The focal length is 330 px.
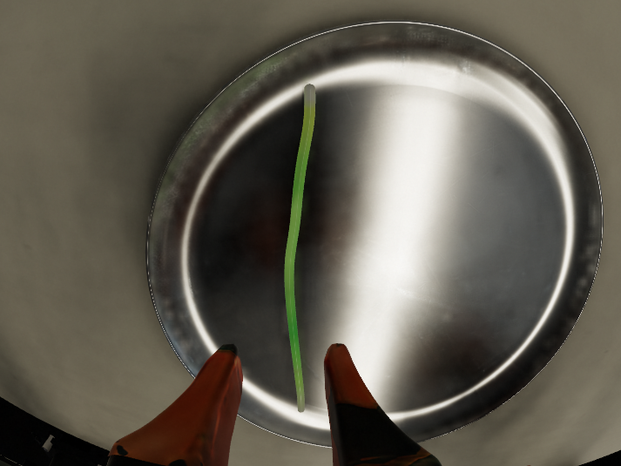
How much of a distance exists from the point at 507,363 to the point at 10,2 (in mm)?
417

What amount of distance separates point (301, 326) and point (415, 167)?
0.105 metres

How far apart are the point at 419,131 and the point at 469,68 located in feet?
0.131

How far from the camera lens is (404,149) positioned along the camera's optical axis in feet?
0.483

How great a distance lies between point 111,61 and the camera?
13.4 centimetres

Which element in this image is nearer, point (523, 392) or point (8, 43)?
point (8, 43)

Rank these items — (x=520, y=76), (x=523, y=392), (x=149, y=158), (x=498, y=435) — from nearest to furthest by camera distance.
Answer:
(x=520, y=76) < (x=149, y=158) < (x=523, y=392) < (x=498, y=435)

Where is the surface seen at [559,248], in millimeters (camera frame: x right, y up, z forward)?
(150, -9, 162)

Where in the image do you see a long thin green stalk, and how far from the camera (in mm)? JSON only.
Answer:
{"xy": [299, 169], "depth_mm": 146}

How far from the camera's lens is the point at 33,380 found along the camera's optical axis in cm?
22.9

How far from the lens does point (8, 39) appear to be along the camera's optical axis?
0.123 meters

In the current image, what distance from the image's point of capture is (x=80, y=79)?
0.137 m

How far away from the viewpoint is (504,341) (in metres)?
0.186

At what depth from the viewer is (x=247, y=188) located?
156 millimetres

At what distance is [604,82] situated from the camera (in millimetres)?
126

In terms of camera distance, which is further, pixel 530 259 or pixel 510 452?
pixel 510 452

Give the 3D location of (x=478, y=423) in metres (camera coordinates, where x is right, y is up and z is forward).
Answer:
(0.140, -0.158, 0.221)

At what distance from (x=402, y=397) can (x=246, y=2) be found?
0.250 m
